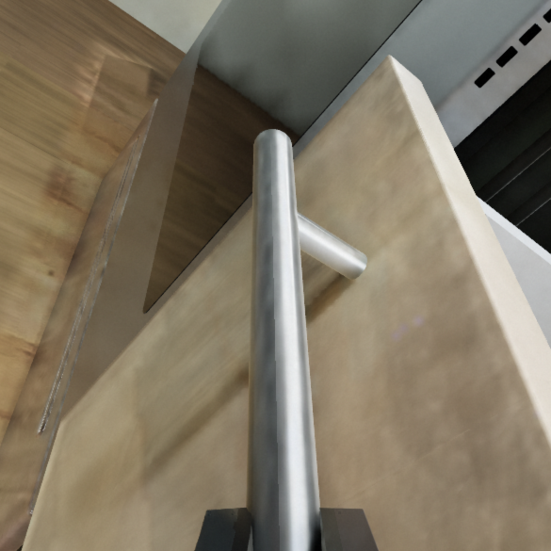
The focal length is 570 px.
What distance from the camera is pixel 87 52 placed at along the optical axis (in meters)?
1.401

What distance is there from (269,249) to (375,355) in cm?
3.7

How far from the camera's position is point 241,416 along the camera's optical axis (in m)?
0.178

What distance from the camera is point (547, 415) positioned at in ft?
0.318

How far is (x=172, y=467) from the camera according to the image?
202 mm

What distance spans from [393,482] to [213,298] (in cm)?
14.2

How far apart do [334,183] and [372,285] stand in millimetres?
59

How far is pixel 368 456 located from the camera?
0.125m

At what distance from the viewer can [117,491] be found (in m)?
0.234

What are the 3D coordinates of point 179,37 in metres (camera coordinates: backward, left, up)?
(-1.729, 0.291, 0.722)

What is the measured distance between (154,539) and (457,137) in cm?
19.3

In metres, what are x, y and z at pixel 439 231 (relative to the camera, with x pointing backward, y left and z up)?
(-0.140, -0.040, 0.011)

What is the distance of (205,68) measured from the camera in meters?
0.734

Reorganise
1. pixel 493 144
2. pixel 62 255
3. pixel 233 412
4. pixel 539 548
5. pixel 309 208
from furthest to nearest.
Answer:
pixel 62 255 → pixel 493 144 → pixel 309 208 → pixel 233 412 → pixel 539 548

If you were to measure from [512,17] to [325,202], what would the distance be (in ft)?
0.344

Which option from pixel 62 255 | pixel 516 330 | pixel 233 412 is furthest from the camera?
pixel 62 255

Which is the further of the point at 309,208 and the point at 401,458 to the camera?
the point at 309,208

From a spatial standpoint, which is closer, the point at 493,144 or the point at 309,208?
the point at 309,208

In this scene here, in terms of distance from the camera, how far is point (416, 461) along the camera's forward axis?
0.372 feet

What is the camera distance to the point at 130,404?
0.885ft

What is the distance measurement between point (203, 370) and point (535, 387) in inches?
5.47

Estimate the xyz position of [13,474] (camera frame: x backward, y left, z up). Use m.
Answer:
(-0.571, 0.260, -0.197)
